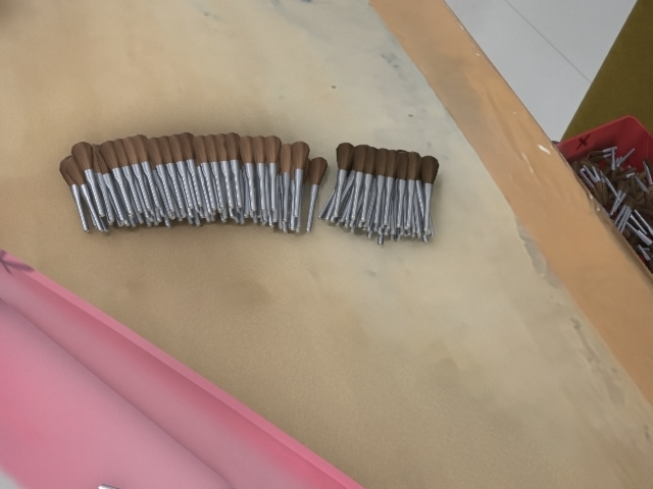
> Tell me: pixel [77, 304] or pixel [288, 161], which is nearer the camera?
pixel [77, 304]
> Based on this photo, what's the distance between pixel [288, 216] and pixel [100, 417], in centimeters? Round it.
14
> What is the depth value of pixel [648, 151], in centimeters? Round it.
57
> Find which of pixel [639, 252] and pixel [100, 417] lies farther from the camera.
pixel [639, 252]
> What's the depth of pixel [303, 465] in this frame, in centimeters? Round it.
16
